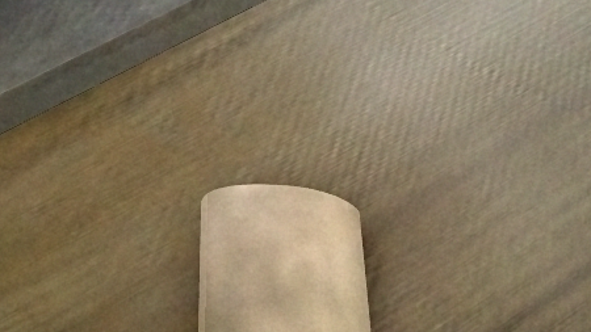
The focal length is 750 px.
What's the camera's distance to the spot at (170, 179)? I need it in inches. About 7.0 in from the camera.
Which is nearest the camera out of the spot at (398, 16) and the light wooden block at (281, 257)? That would be the light wooden block at (281, 257).
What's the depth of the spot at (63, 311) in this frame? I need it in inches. Its depth is about 6.3 in.
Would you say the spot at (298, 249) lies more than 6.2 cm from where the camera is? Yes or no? yes
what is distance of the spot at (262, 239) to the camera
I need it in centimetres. I'd say 13.5 cm.
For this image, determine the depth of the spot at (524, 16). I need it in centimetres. The spot at (524, 16) sits about 20.3 cm away.
